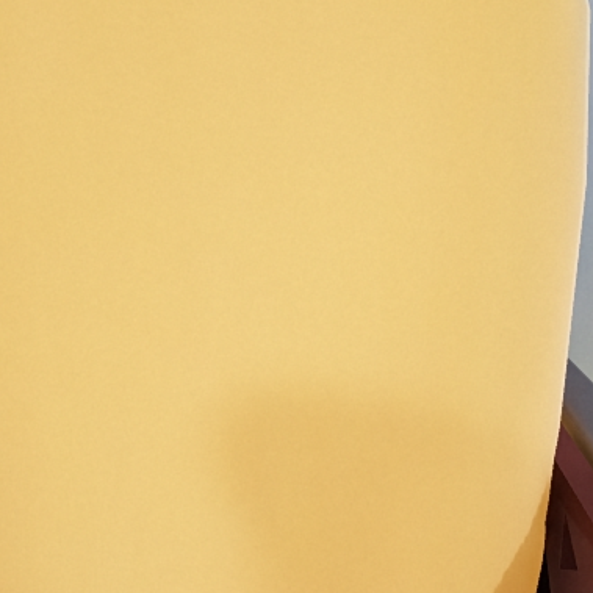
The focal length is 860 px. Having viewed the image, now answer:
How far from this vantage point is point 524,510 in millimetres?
47

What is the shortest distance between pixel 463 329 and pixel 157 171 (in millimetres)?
16

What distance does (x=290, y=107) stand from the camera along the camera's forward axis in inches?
1.28

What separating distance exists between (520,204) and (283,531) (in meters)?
0.018

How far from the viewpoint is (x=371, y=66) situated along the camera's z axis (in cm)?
3.3

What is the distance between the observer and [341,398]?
0.119 feet

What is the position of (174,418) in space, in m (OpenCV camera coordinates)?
(-0.005, 0.005, 0.035)

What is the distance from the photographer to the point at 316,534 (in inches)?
1.49

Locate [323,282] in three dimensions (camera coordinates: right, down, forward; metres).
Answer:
(0.001, -0.001, 0.035)

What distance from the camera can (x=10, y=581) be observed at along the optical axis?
0.121 feet

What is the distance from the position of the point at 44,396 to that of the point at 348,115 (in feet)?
0.053

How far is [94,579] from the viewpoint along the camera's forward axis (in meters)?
0.036

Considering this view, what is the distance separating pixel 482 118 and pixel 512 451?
18 millimetres

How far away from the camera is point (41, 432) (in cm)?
3.5

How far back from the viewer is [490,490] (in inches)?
1.69

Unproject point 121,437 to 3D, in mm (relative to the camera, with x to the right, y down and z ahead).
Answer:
(-7, 6, 35)

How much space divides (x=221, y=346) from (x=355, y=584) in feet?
0.044
